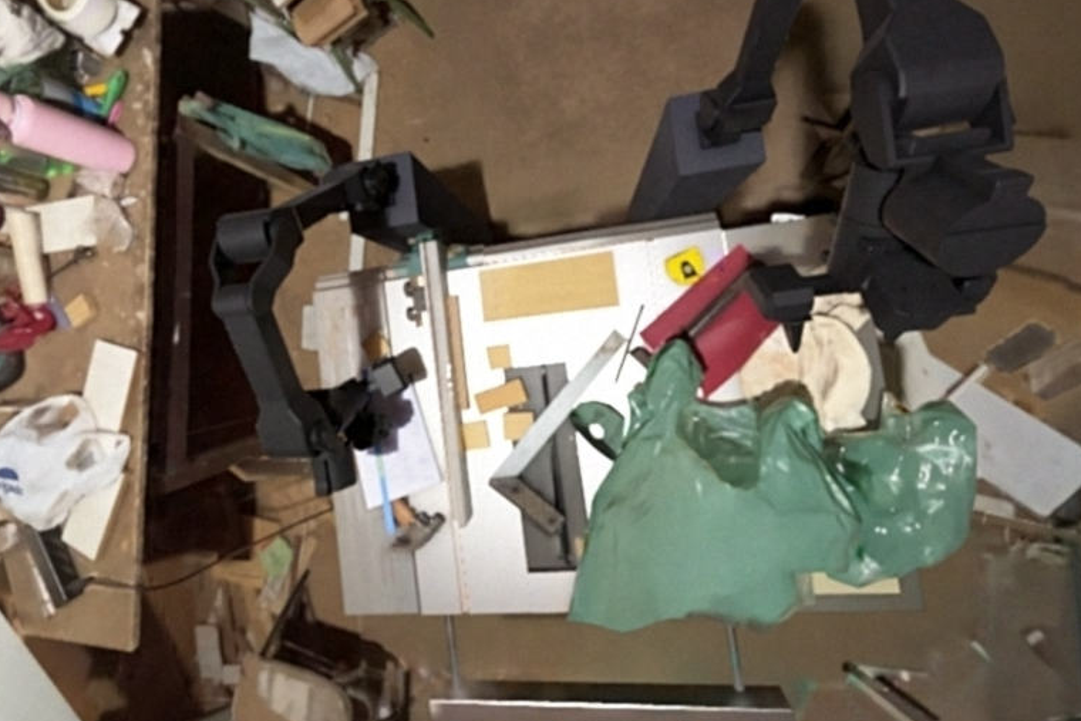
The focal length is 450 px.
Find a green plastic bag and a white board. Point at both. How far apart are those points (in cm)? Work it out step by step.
Green plastic bag: at (677, 471), depth: about 55.4 cm
White board: at (123, 371), depth: about 95.7 cm
Gap in the image plane: about 103.7 cm
Depth gap = 95.7 - 55.4 = 40.3 cm
Distance = sqrt(gap in the image plane^2 + depth gap^2) = sqrt(103.7^2 + 40.3^2) = 111.3 cm
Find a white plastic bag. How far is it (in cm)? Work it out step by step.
Location: (34, 448)
Opposite edges: (13, 419), (86, 492)
Size in pixels = sqrt((86 - 13)^2 + (492 - 419)^2) = 103 px
Physical size: about 19.9 cm
Depth = focal length * physical size / size in pixels = 450 * 19.9 / 103 = 86.9 cm
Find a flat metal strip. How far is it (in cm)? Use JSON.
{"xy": [509, 488], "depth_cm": 77.5}
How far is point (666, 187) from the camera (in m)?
0.888
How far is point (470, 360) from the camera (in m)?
0.823
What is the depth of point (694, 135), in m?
0.769
